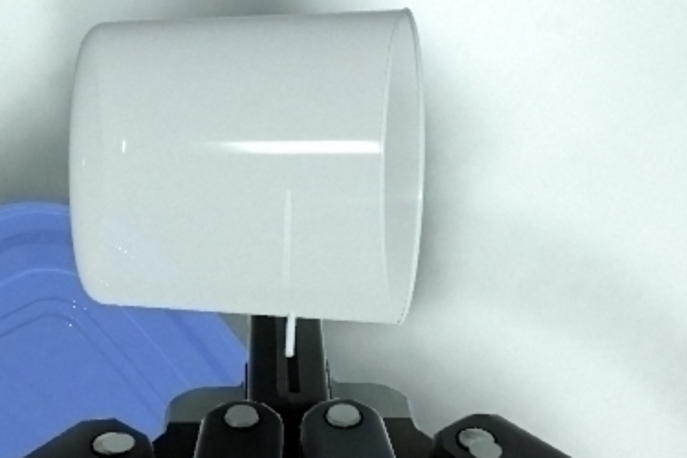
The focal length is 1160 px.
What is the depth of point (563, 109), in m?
0.286
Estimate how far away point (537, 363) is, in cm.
31.2
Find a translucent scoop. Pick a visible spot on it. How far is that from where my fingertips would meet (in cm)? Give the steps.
Where the fingertips would meet: at (283, 337), depth ≈ 21.0 cm
Translucent scoop: at (288, 105), depth ≈ 15.7 cm
Ahead = object depth - fingertip depth = 15.7 - 21.0 = -5.3 cm
Right of the fingertips ≈ -0.1 cm
Down from the fingertips ≈ -3.4 cm
Total distance = √(ahead² + right² + down²) = √((-5.3)² + (-0.1)² + (-3.4)²) = 6.3 cm
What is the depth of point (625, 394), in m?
0.316
